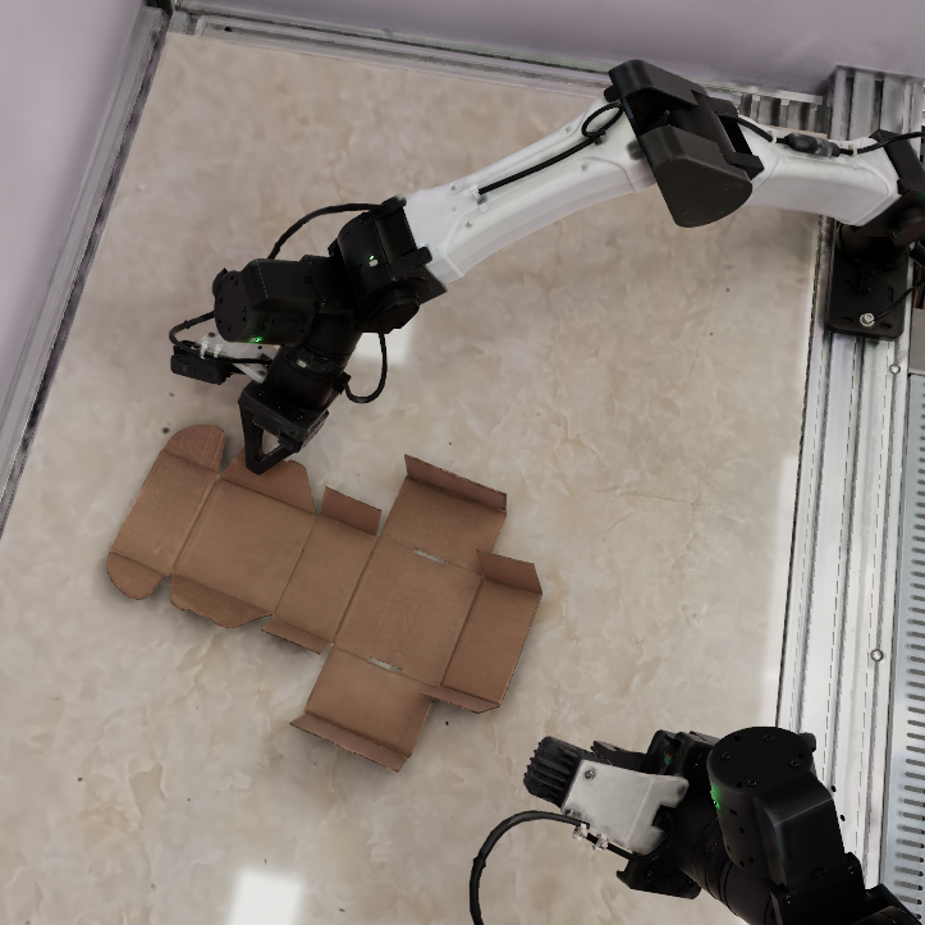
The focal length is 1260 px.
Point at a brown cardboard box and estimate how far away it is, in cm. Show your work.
Location: (187, 513)
Endpoints: (138, 495), (518, 662)
Apparent size = sqrt((518 - 138)**2 + (662 - 495)**2) = 415 px
Actual size ~ 37.4 cm
Distance = focal length * actual size / apparent size = 1260 * 37.4 / 415 = 113.6 cm
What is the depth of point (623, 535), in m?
1.137
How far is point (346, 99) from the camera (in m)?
1.325
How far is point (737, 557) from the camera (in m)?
1.127
